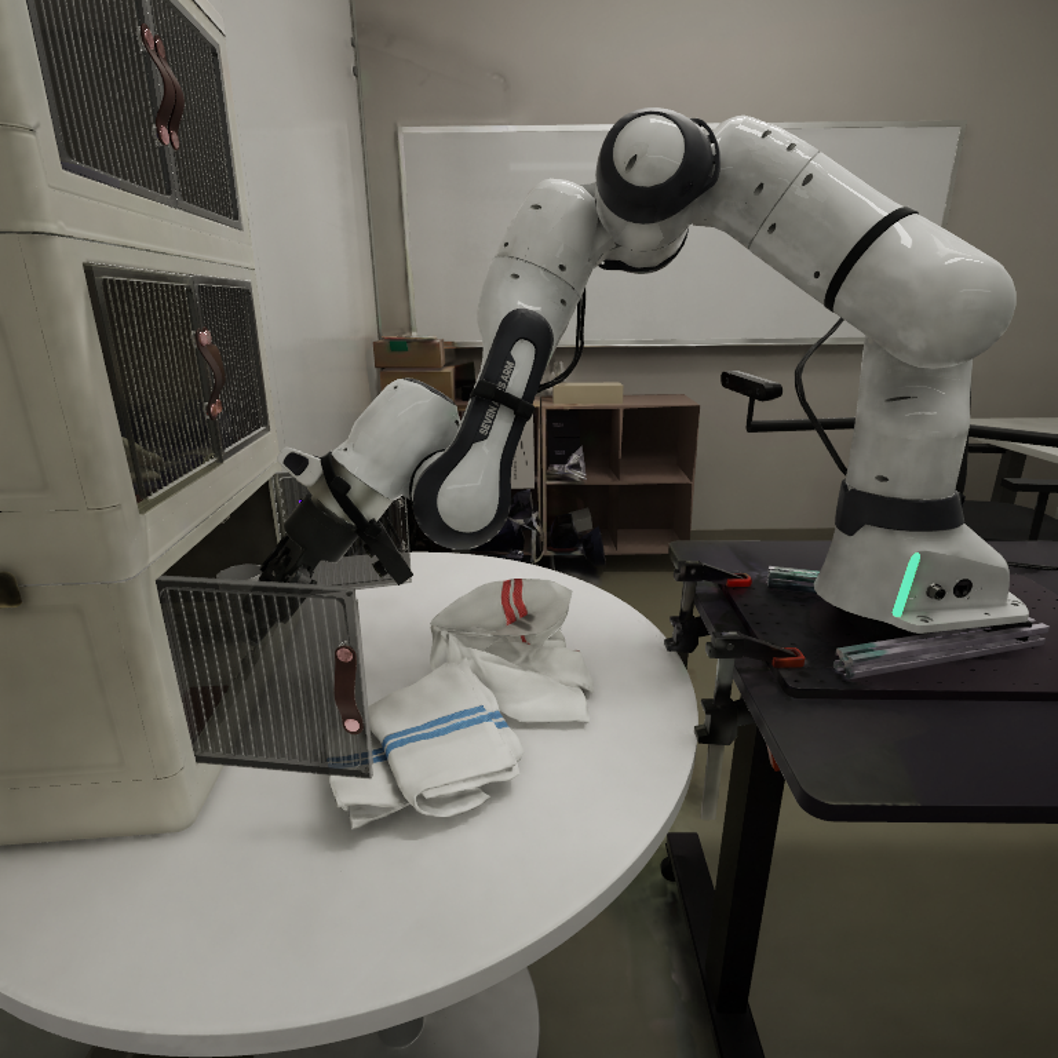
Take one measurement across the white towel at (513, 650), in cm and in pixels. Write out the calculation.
True span ~ 19.9 cm
Edge pixels: (431, 650), (579, 650)
Span in the image = 579 - 431 = 148 px
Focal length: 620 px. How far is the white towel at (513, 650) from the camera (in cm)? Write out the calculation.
Depth = focal length * true span / span in the image = 620 * 19.9 / 148 = 83.4 cm
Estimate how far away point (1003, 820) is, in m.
0.521
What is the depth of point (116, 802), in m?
0.587
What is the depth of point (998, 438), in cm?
106.5
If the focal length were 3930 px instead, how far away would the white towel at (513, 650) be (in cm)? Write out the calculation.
Depth = focal length * true span / span in the image = 3930 * 19.9 / 148 = 528.4 cm
